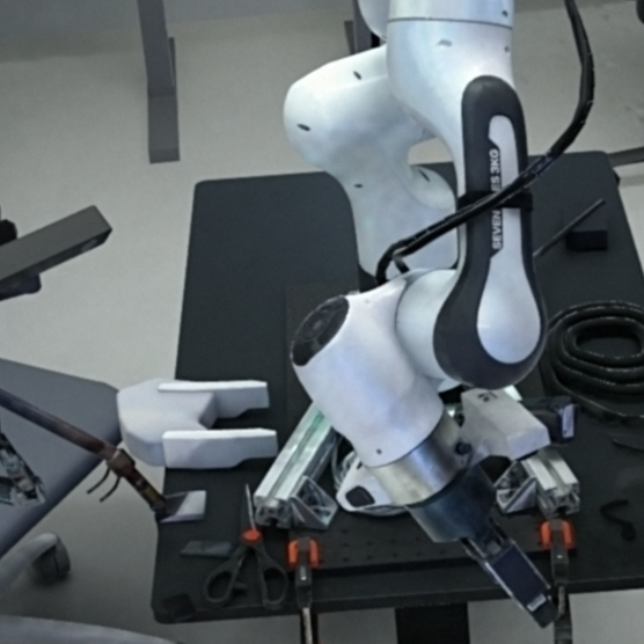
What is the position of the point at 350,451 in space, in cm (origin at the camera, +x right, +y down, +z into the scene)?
(3.2, 14.5, 225.9)

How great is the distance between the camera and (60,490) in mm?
2691

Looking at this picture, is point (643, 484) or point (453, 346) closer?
point (453, 346)

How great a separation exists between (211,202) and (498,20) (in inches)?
46.23

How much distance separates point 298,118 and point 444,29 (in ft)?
1.244

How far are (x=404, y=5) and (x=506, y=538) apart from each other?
1.570 feet

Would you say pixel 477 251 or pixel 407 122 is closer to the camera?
pixel 477 251

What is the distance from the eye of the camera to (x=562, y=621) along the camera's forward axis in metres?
2.036

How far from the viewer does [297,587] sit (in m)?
2.009

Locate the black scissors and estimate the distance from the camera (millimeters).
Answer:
(254, 543), 2124 millimeters

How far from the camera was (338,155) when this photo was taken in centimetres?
206.7

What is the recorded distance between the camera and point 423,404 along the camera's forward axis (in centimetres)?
172.8

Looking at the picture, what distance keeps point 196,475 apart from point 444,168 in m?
0.802

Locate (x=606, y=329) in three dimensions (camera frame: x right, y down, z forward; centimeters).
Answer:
(34.8, 0.9, 245.0)

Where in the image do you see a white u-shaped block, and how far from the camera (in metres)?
[178,412], 2.307 metres

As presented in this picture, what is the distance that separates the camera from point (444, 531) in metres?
1.765

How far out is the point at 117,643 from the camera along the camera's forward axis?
2938mm

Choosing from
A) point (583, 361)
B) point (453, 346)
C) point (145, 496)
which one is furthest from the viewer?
point (583, 361)

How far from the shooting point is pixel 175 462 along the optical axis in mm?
2272
